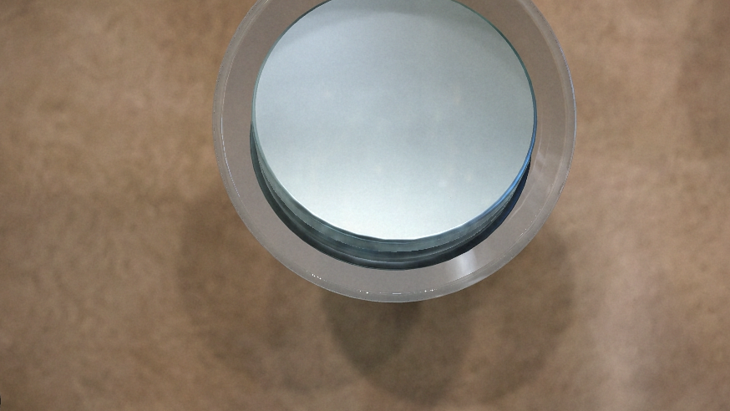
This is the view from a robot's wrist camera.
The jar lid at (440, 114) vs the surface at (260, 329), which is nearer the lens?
Measured from the camera, the closer of the jar lid at (440, 114) and the surface at (260, 329) is the jar lid at (440, 114).

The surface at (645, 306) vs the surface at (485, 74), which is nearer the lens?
Measured from the camera, the closer of the surface at (645, 306) and the surface at (485, 74) is the surface at (485, 74).

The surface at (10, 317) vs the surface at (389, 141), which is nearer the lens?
Measured from the camera, the closer of the surface at (10, 317) and the surface at (389, 141) is the surface at (389, 141).

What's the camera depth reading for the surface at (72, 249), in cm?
The surface at (72, 249) lies at roughly 19.6 cm from the camera.

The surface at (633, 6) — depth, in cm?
In camera coordinates, the surface at (633, 6) has a depth of 18.4 cm.

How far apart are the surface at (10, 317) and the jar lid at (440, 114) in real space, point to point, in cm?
Between the surface at (10, 317) and the jar lid at (440, 114), the distance is 11.7 cm.

